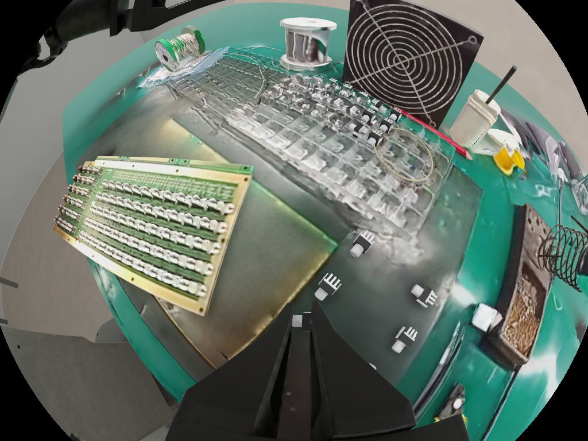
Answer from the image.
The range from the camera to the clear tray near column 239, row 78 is 221 mm.
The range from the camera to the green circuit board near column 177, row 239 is 124 mm.
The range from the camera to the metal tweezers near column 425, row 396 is 88 mm.
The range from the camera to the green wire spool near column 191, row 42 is 236 mm.
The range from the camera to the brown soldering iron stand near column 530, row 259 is 107 mm.
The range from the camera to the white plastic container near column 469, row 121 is 146 mm.
